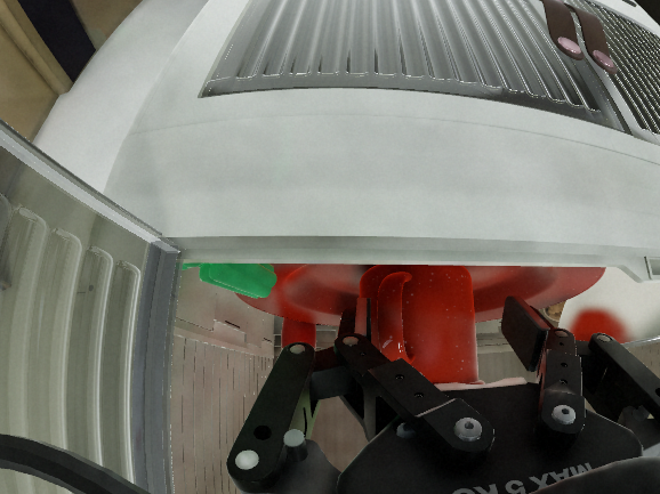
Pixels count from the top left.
1. Before approaching pixel x=548, y=9, how far must I move horizontally and vertically to be lined up? Answer in centimetres.
7.3 centimeters to the right, 17.7 centimeters up.
2. Looking down the gripper's axis, how far ahead of the tips is pixel x=548, y=9? Answer in centimetres.
About 2.4 centimeters.
